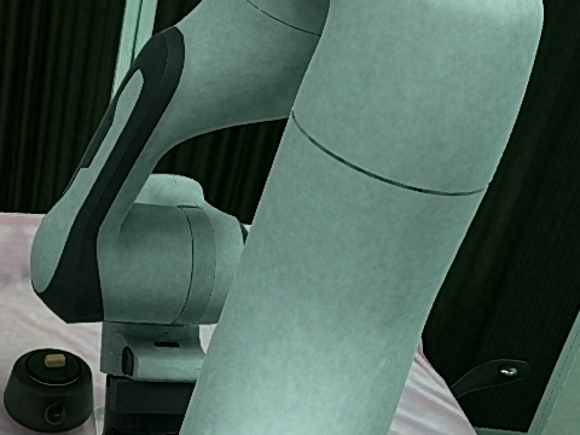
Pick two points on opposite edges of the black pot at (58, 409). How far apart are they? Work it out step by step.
True span ≈ 9.3 cm
Edges: (4, 391), (93, 391)
Span in pixels = 93 - 4 = 89 px
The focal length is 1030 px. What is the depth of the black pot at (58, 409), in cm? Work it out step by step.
Distance from the camera = focal length · true span / span in pixels = 1030 · 9.3 / 89 = 107.6 cm
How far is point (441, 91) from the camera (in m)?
0.473
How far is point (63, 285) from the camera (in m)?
0.775
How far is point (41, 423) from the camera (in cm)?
107.8
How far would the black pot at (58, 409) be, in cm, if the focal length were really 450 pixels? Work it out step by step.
Distance from the camera = focal length · true span / span in pixels = 450 · 9.3 / 89 = 47.0 cm
